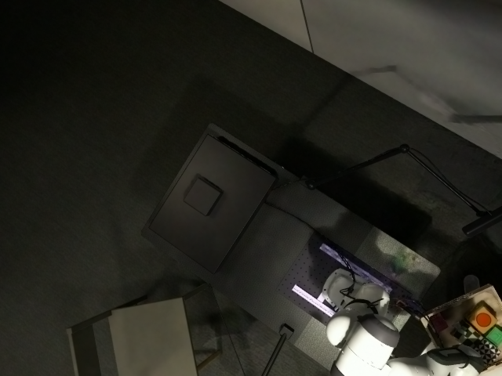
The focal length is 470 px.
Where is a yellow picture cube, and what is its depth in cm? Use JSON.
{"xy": [485, 323], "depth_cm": 175.9}
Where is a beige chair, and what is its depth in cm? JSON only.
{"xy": [160, 323], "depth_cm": 240.4}
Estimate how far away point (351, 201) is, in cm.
267.1
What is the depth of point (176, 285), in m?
2.863
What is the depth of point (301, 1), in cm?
204.8
